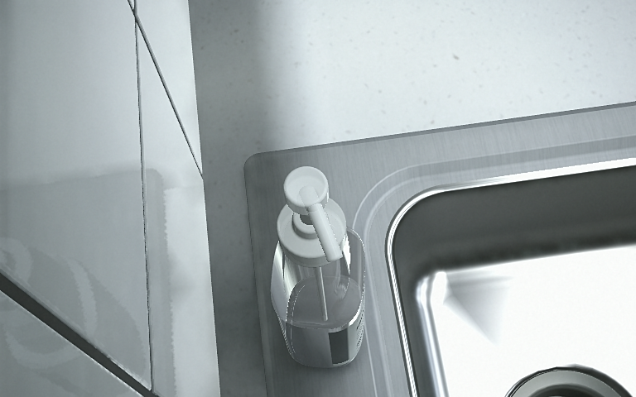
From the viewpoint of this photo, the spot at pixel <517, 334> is 68 cm away.
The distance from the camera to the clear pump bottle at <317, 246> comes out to 38 cm.
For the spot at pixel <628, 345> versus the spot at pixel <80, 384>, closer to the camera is the spot at pixel <80, 384>.
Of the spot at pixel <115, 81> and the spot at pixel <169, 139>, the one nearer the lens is the spot at pixel <115, 81>.
